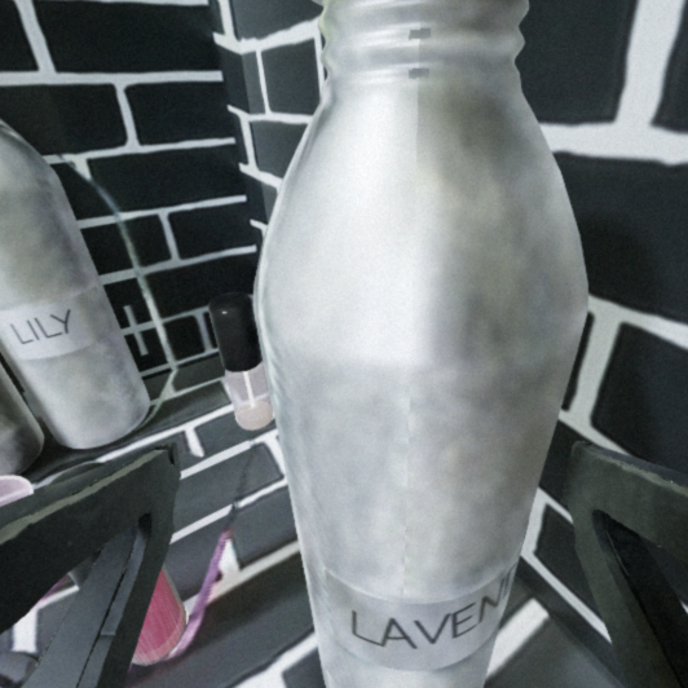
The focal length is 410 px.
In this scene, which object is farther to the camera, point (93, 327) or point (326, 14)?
point (93, 327)

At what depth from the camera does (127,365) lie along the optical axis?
0.271 meters

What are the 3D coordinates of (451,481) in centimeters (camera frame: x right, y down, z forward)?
(1.8, 2.2, 6.8)

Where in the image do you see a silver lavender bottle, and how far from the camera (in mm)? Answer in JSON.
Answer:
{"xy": [440, 442], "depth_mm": 63}

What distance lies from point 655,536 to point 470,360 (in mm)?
40

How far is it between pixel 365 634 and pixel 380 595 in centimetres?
1.9

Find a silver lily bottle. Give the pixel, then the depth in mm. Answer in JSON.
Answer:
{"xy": [25, 236], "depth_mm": 203}

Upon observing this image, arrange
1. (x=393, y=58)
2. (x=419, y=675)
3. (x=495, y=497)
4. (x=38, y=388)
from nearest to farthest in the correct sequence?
(x=393, y=58) → (x=495, y=497) → (x=419, y=675) → (x=38, y=388)

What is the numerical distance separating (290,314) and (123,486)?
0.039 meters

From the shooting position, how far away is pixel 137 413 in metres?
0.282

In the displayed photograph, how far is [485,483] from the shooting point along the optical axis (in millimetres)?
69

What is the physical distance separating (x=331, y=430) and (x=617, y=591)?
0.183 ft

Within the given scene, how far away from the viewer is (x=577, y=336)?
2.53 inches

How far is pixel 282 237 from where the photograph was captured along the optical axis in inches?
2.51

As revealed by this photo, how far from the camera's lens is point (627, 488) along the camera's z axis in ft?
0.220

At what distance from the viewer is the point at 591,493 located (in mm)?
77

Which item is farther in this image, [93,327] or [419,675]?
[93,327]

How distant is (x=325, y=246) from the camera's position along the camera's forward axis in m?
0.057

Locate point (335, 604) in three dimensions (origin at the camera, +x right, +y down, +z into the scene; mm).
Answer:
(-2, 61, 100)
